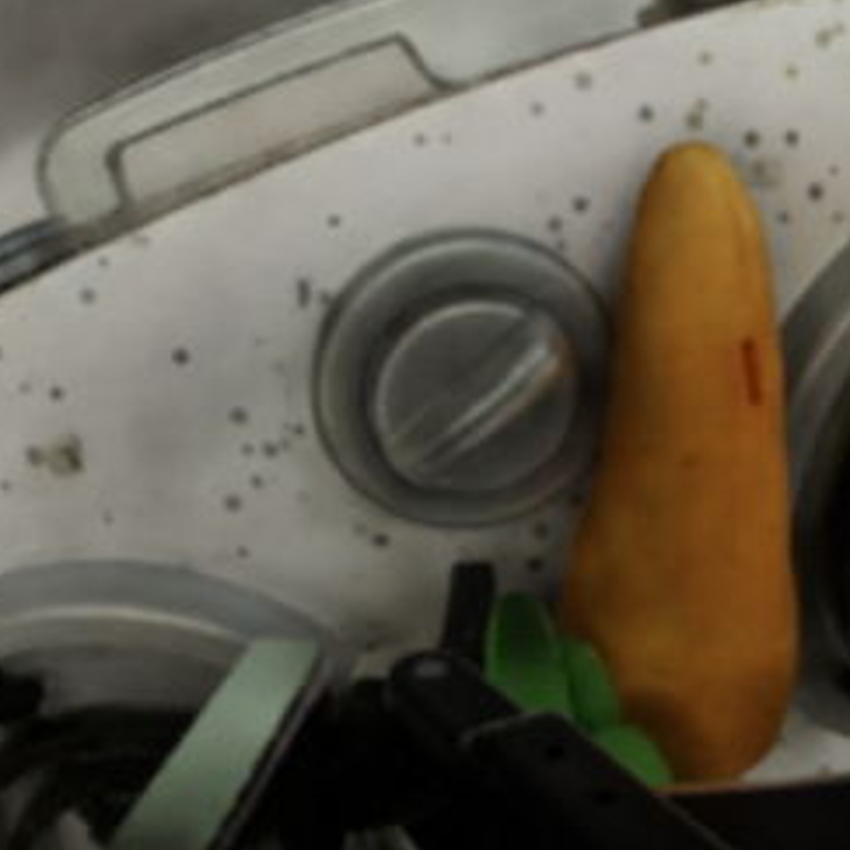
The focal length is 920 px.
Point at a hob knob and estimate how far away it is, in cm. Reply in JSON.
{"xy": [428, 386], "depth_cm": 14.5}
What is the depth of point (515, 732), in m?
0.095
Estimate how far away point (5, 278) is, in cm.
16.4
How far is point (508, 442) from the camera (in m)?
0.150
